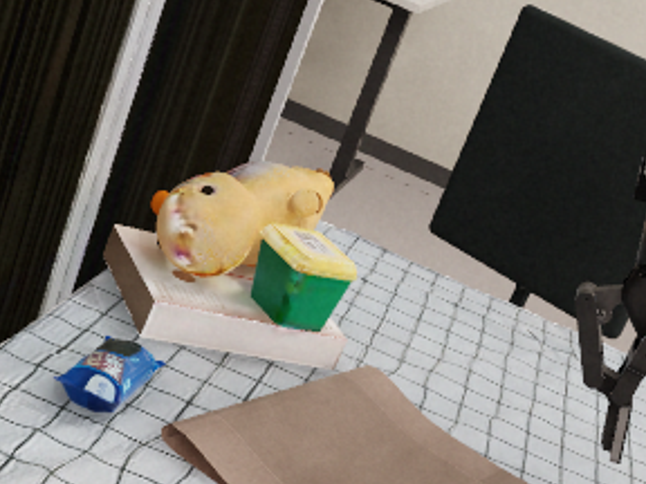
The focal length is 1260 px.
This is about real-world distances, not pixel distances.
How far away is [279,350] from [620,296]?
1.718 feet

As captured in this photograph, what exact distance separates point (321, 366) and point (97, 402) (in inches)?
11.77

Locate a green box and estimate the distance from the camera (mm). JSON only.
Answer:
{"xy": [310, 301], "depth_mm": 1178}

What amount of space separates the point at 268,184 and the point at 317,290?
13.1 centimetres

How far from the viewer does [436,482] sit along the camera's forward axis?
1083 mm

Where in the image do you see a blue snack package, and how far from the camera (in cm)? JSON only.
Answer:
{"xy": [99, 391], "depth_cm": 97.4}

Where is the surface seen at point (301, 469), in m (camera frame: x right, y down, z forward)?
(-0.017, 0.185, 1.016)

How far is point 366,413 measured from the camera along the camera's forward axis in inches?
44.99

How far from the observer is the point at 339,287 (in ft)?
3.89

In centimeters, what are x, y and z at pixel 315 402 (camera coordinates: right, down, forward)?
(-0.7, 14.2, 110.9)

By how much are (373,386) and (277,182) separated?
22.6cm

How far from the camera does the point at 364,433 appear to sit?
111.3 centimetres

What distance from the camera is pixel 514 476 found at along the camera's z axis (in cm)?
114.8

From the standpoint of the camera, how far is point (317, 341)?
1207mm

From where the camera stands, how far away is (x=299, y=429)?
1.06m

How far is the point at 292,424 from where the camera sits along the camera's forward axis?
41.78 inches

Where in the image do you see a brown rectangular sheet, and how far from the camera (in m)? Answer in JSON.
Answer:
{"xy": [357, 433], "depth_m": 1.107}

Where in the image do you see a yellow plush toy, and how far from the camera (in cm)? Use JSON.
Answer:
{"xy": [214, 205], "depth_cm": 117.5}

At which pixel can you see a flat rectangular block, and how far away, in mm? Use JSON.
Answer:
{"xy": [194, 321], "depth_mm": 1153}
